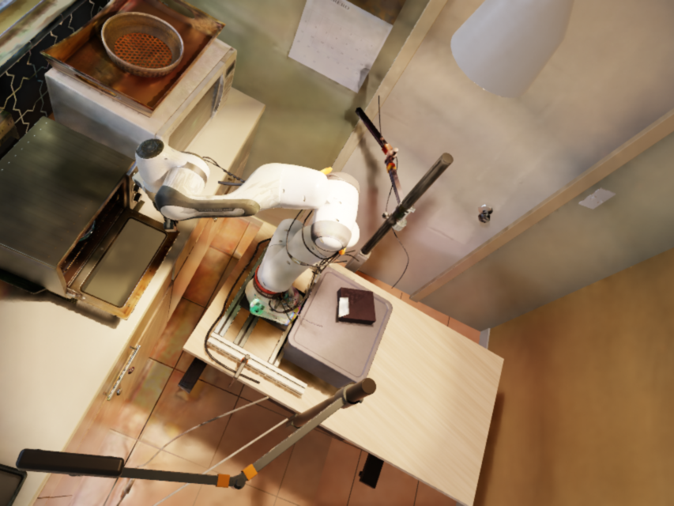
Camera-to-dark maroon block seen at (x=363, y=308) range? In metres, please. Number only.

1.6

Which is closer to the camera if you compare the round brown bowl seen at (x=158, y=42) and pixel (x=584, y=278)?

round brown bowl seen at (x=158, y=42)

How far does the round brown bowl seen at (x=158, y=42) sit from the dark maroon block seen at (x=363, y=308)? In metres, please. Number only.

1.2

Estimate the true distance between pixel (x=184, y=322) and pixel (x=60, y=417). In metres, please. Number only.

1.2

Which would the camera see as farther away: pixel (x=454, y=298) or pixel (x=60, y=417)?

pixel (x=454, y=298)

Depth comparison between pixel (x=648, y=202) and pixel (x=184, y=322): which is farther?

pixel (x=184, y=322)

